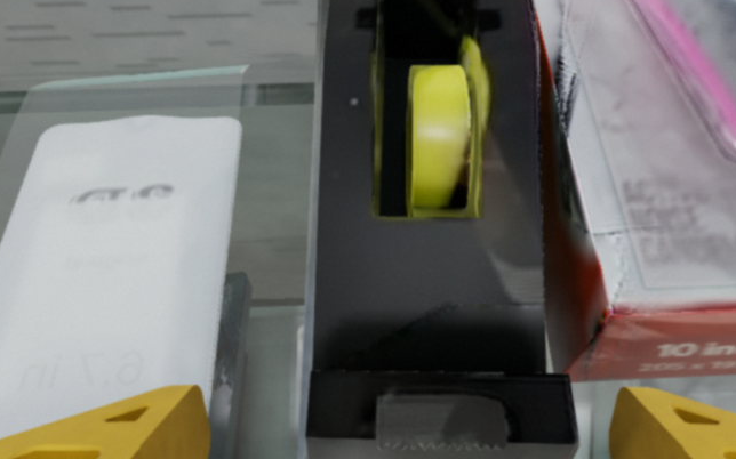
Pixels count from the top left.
**Is pixel (354, 238) nearer to the camera than pixel (657, 450), or the other way round?**
pixel (657, 450)

**With pixel (679, 9) as zero, what's the depth of pixel (39, 151), in centimeters?**
6.1 cm

**How far is pixel (127, 315) from where the picture was taken, in centimeters?**
17.2 cm

**Depth of the yellow tape roll at (436, 131) from the viewer, in centimeters?**
11.8 cm

**i need the depth for pixel (358, 248)
(in centimeters)**
11.8 cm

**I want to know how far pixel (191, 402) is from the camera. (in centimeters)**
9.0 cm

**How far are pixel (679, 9) and the yellow tape roll at (436, 131) from each other, in centimeters?**
8.5 cm

